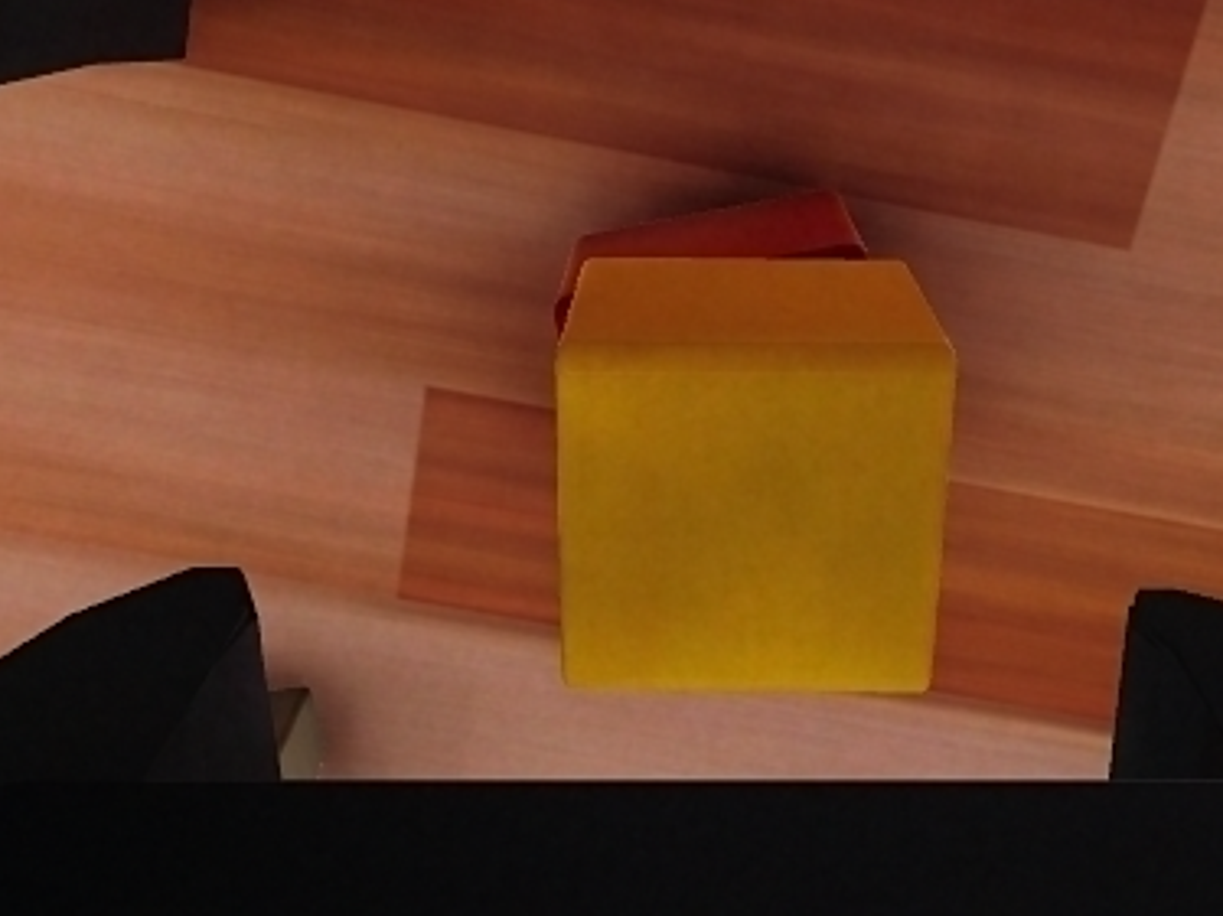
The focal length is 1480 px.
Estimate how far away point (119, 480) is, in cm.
17.5
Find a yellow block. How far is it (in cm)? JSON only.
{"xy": [774, 471], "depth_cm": 11.0}
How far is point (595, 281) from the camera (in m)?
0.12
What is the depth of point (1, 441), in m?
0.17
